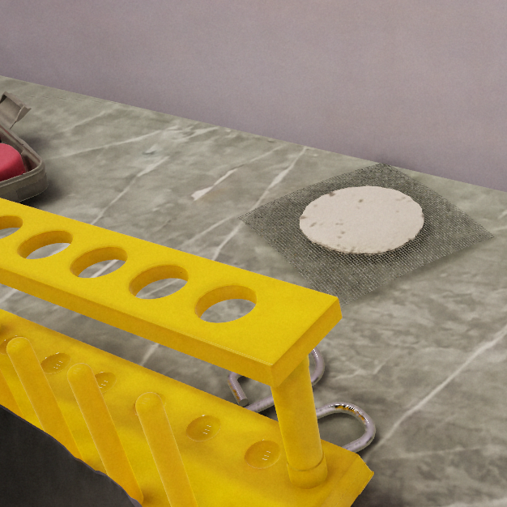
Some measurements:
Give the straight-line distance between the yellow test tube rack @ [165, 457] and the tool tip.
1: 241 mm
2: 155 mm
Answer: 2: 155 mm
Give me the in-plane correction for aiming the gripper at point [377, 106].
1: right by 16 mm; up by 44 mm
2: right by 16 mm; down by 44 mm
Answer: 1: right by 16 mm; up by 44 mm
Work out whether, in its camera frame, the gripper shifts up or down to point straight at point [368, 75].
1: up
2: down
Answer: 1: up
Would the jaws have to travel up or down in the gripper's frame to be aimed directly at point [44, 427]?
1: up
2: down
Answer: 2: down
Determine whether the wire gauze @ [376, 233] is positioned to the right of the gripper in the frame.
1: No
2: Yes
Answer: 2: Yes
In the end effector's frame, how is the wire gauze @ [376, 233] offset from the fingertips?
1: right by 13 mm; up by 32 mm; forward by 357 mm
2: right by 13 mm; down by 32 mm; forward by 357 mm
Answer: 2: right by 13 mm; down by 32 mm; forward by 357 mm
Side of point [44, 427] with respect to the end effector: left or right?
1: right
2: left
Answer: 2: left
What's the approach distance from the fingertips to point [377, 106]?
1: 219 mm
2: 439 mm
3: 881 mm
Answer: 2: 439 mm
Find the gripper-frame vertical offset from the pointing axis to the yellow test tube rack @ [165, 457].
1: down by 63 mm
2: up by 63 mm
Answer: 1: down by 63 mm
